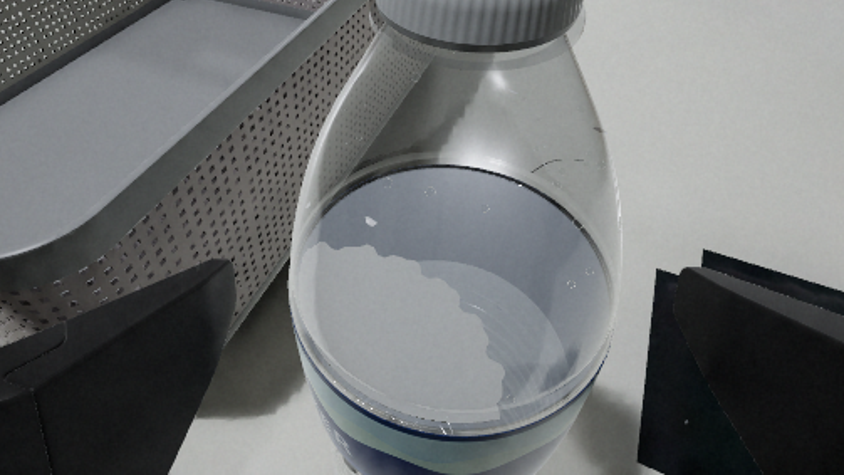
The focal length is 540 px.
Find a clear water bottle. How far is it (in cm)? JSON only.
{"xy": [452, 338], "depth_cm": 7.7}
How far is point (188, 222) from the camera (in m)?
0.18
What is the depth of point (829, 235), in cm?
29.2
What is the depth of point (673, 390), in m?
0.23
